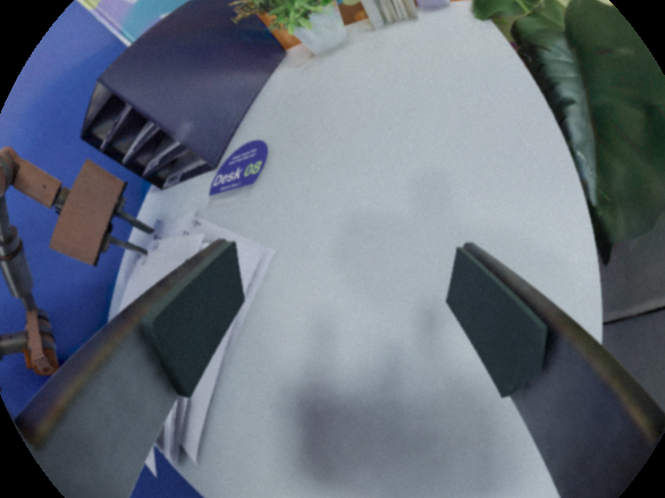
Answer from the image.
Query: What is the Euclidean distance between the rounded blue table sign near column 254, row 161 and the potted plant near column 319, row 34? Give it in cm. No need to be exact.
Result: Approximately 29 centimetres
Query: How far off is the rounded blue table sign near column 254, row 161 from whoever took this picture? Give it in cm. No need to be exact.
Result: Approximately 33 centimetres
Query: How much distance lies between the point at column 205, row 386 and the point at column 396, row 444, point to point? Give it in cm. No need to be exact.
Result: Approximately 20 centimetres
